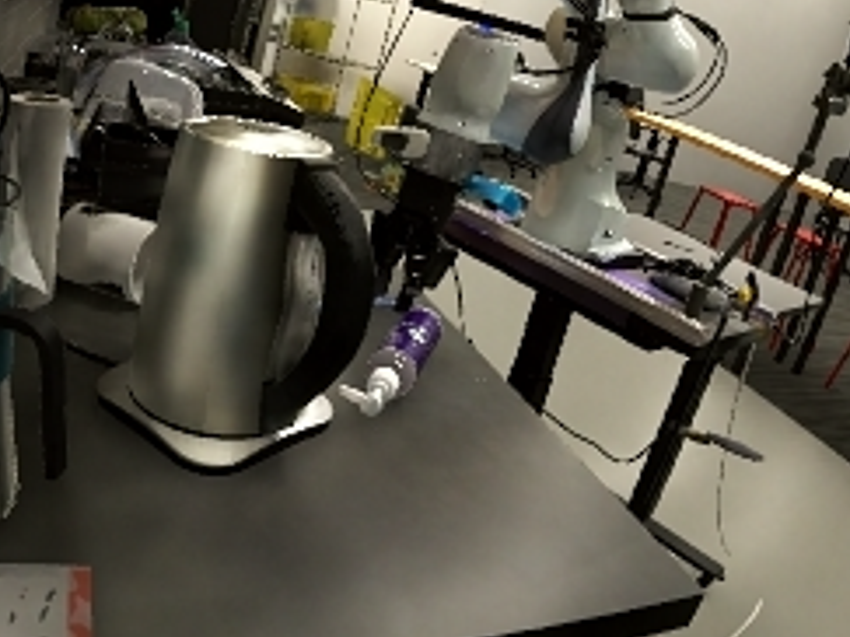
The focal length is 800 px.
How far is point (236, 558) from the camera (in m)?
0.49
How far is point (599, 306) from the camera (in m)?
1.18
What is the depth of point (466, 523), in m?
0.61
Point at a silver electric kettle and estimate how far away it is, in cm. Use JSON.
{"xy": [257, 362], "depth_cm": 56.9}
